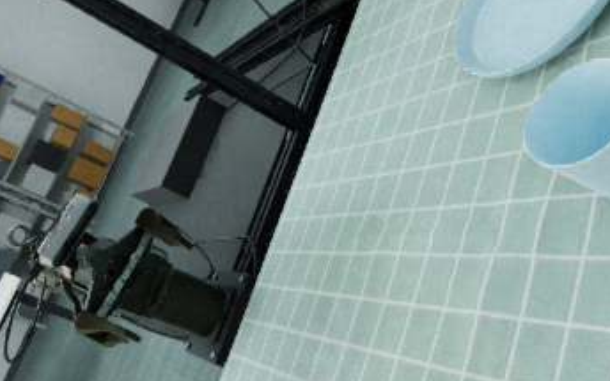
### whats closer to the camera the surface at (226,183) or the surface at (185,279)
It looks like the surface at (185,279) is nearer.

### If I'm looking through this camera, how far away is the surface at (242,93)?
Its depth is about 941 millimeters.

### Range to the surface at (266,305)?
About 768 millimeters from the camera.

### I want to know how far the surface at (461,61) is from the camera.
Roughly 619 millimeters.

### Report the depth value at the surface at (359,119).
About 783 millimeters.

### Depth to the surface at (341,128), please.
About 813 millimeters.

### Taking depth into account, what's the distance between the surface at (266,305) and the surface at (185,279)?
I get 117 millimeters.

